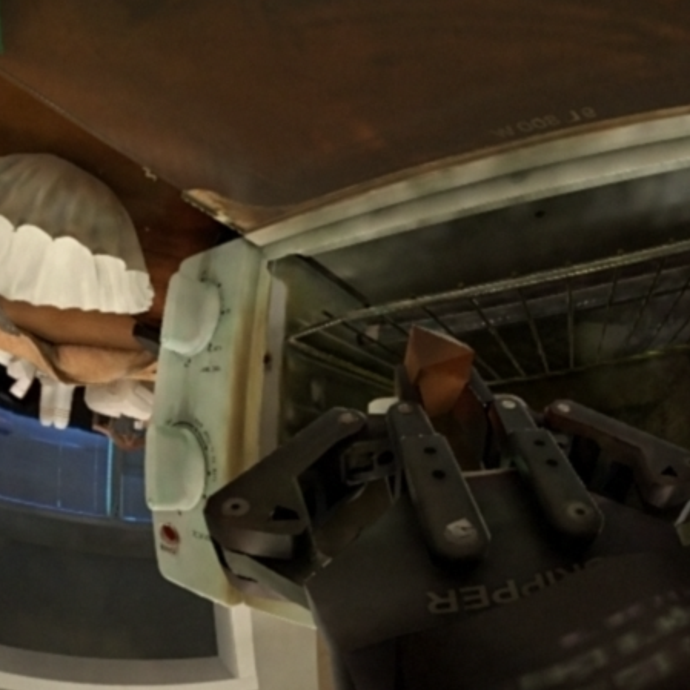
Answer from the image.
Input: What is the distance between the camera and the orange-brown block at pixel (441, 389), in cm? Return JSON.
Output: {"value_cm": 15.0}
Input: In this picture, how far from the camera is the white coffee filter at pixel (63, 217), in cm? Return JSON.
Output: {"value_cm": 14.0}
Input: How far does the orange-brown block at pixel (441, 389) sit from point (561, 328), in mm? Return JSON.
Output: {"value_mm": 209}
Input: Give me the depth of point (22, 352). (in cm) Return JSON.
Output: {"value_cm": 45.7}
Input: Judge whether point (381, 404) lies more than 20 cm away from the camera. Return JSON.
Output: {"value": false}
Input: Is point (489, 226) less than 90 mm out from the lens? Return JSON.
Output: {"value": false}
